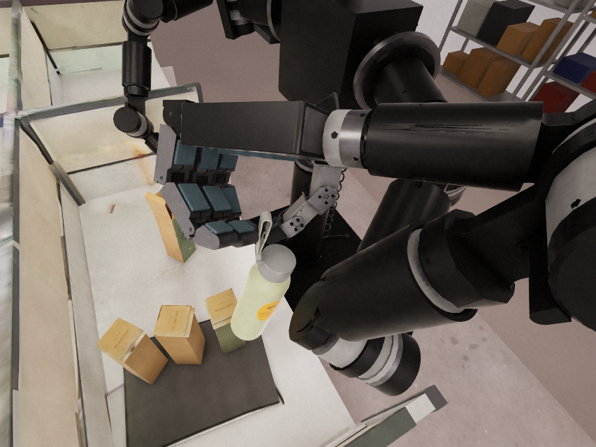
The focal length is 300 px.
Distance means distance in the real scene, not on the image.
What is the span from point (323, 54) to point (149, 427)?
3.019 feet

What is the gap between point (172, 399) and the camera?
70.0 centimetres

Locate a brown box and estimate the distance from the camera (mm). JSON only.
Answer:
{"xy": [181, 321], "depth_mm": 607}

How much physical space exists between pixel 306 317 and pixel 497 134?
0.24m

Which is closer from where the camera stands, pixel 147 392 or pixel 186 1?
pixel 147 392

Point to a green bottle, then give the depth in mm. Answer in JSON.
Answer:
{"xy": [254, 307], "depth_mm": 414}

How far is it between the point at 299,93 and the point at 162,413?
0.86m

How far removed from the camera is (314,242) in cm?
125.5

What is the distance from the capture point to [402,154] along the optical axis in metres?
0.19

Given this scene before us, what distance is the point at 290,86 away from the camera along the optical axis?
0.84 metres

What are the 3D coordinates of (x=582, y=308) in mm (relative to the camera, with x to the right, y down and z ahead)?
(105, 31, 115)

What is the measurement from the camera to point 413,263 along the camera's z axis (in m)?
0.20

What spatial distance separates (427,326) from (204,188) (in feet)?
0.75

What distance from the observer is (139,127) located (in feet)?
2.55

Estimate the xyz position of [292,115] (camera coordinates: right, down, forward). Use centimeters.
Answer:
(-0.4, -7.0, 19.4)

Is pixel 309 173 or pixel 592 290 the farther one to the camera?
pixel 309 173

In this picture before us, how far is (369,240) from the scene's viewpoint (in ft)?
1.20

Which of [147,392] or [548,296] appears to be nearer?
[548,296]

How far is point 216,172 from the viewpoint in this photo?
1.090 ft
